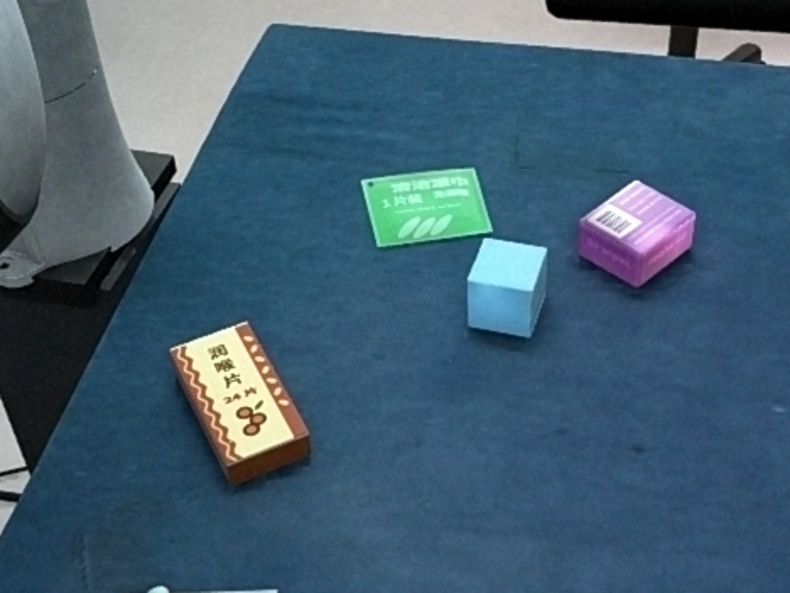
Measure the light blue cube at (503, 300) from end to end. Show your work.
Real span ≈ 6.7 cm
Endpoints: (498, 332), (513, 243)
Span in the image = √((513 − 498)² + (332 − 243)²) = 90 px
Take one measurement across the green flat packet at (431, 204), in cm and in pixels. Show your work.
Real span ≈ 9.6 cm
Endpoints: (369, 213), (482, 198)
Span in the image = √((482 − 369)² + (213 − 198)²) = 114 px
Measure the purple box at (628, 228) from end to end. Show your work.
Real span ≈ 7.5 cm
Endpoints: (595, 209), (677, 256)
Span in the image = √((677 − 595)² + (256 − 209)²) = 95 px
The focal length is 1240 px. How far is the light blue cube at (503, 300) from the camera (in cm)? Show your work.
Distance = focal length × real span ÷ span in the image = 1240 × 6.7 ÷ 90 = 92.3 cm
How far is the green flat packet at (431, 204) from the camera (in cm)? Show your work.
Distance = focal length × real span ÷ span in the image = 1240 × 9.6 ÷ 114 = 104.4 cm
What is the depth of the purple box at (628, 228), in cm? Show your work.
Distance = focal length × real span ÷ span in the image = 1240 × 7.5 ÷ 95 = 97.9 cm
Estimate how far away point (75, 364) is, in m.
1.045
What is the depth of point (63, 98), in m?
0.907
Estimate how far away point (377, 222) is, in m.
1.024
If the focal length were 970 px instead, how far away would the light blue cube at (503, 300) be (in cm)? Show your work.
Distance = focal length × real span ÷ span in the image = 970 × 6.7 ÷ 90 = 72.2 cm
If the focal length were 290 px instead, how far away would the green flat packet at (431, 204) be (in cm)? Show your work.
Distance = focal length × real span ÷ span in the image = 290 × 9.6 ÷ 114 = 24.4 cm
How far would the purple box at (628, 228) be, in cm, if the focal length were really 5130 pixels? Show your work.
Distance = focal length × real span ÷ span in the image = 5130 × 7.5 ÷ 95 = 405.0 cm
